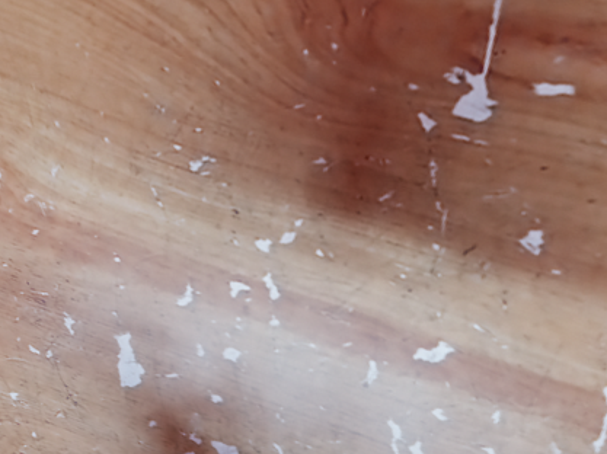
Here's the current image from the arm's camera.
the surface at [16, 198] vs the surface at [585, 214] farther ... the surface at [16, 198]
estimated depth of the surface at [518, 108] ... 128 mm
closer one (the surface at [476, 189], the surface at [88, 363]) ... the surface at [476, 189]
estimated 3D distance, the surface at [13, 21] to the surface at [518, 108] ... 158 mm
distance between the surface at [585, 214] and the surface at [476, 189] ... 30 mm
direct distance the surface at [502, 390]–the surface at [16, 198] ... 168 mm
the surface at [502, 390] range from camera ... 146 mm
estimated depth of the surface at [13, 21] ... 141 mm
